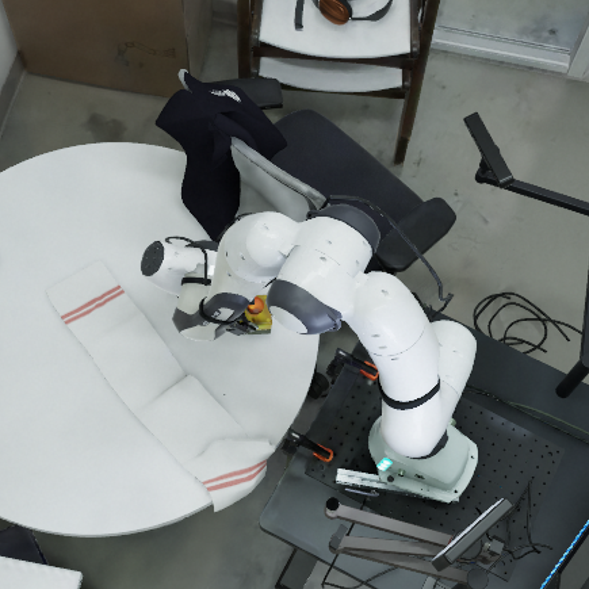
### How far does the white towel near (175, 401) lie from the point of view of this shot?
Roughly 209 centimetres

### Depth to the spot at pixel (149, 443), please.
Roughly 207 centimetres

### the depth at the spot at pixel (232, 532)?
Roughly 273 centimetres

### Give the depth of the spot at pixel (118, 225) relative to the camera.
Roughly 227 centimetres

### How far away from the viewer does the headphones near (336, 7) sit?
Roughly 269 centimetres

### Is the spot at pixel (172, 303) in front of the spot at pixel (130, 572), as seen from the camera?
Yes

